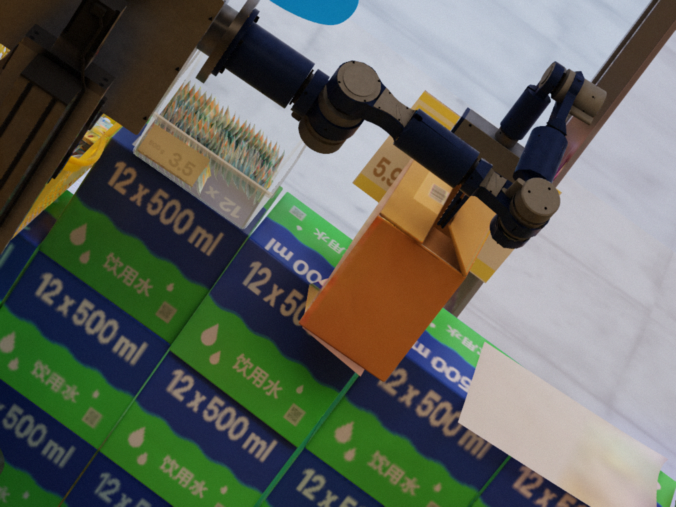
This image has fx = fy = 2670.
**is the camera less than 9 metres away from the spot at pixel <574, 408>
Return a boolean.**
true

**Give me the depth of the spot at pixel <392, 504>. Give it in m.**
4.65 metres

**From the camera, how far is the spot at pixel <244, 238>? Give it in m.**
4.54 metres

